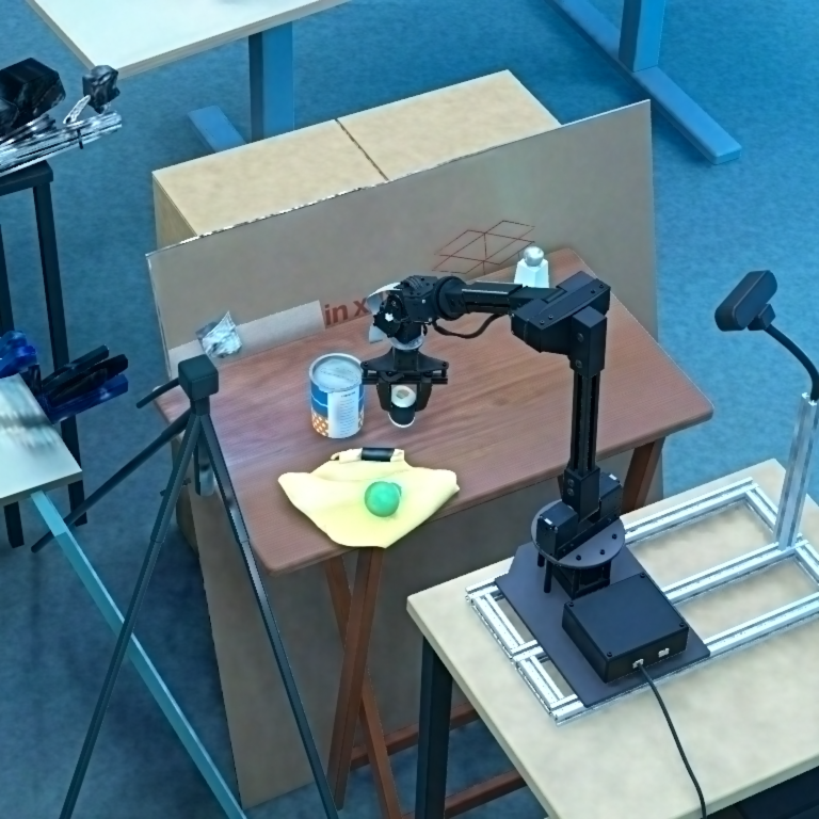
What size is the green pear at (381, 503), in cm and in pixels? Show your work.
Real span ≈ 4.1 cm
Edges: (380, 517), (384, 481)
Span in pixels = √((384 − 380)² + (517 − 481)²) = 36 px
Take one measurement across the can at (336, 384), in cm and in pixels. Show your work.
Real span ≈ 10.1 cm
Edges: (335, 353), (340, 438)
Span in pixels = √((340 − 335)² + (438 − 353)²) = 85 px
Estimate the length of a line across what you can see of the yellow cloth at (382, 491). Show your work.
Real span ≈ 15.8 cm
Edges: (311, 520), (436, 470)
Span in pixels = √((436 − 311)² + (520 − 470)²) = 135 px
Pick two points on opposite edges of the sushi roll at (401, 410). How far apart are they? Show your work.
Real span ≈ 4.8 cm
Edges: (400, 426), (403, 386)
Span in pixels = √((403 − 400)² + (426 − 386)²) = 40 px
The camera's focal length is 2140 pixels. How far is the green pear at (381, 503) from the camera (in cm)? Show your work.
Distance = focal length × real span ÷ span in pixels = 2140 × 4.1 ÷ 36 = 243.7 cm
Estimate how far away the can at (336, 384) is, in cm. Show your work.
Distance = focal length × real span ÷ span in pixels = 2140 × 10.1 ÷ 85 = 254.3 cm
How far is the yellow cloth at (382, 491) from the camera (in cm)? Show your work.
Distance = focal length × real span ÷ span in pixels = 2140 × 15.8 ÷ 135 = 250.5 cm
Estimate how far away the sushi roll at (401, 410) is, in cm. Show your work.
Distance = focal length × real span ÷ span in pixels = 2140 × 4.8 ÷ 40 = 256.8 cm
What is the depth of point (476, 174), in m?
2.714
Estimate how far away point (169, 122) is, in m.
4.168
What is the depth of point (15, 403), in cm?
253.8
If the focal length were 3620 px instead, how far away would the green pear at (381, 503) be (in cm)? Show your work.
Distance = focal length × real span ÷ span in pixels = 3620 × 4.1 ÷ 36 = 412.3 cm
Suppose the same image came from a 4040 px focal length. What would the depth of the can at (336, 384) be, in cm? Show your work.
Distance = focal length × real span ÷ span in pixels = 4040 × 10.1 ÷ 85 = 480.0 cm
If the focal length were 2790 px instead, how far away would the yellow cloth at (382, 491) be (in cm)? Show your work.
Distance = focal length × real span ÷ span in pixels = 2790 × 15.8 ÷ 135 = 326.5 cm
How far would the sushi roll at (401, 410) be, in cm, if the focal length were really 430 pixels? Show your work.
Distance = focal length × real span ÷ span in pixels = 430 × 4.8 ÷ 40 = 51.6 cm
